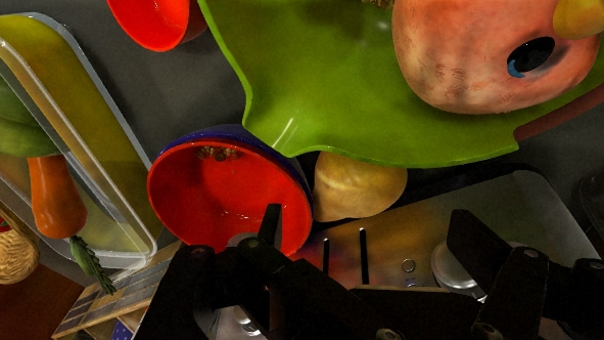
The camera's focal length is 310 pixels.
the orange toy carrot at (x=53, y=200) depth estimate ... 0.280m
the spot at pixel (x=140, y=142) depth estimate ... 0.297m
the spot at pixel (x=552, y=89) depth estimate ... 0.131m
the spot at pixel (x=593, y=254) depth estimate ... 0.172m
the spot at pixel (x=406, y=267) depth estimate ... 0.215m
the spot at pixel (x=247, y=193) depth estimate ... 0.303m
